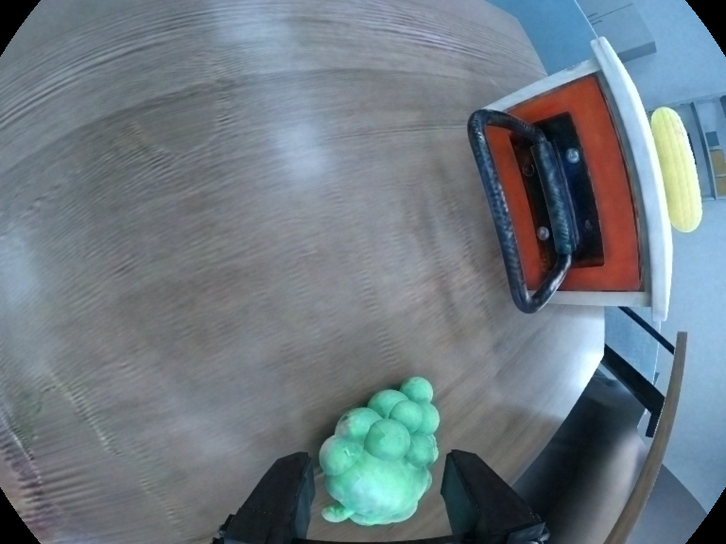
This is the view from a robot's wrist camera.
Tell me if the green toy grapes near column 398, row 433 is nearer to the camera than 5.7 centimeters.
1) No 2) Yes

1) No

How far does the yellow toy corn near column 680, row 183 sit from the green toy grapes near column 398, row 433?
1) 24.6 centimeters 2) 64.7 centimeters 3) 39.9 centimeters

1) 24.6 centimeters

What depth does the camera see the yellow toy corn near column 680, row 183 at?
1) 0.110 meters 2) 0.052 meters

1) 0.110 meters

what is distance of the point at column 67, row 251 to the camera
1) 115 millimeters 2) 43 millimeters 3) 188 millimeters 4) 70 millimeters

4) 70 millimeters

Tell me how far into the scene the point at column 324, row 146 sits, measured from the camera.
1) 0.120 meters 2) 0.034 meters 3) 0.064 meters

1) 0.120 meters

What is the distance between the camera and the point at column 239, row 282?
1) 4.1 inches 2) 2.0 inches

1) 4.1 inches

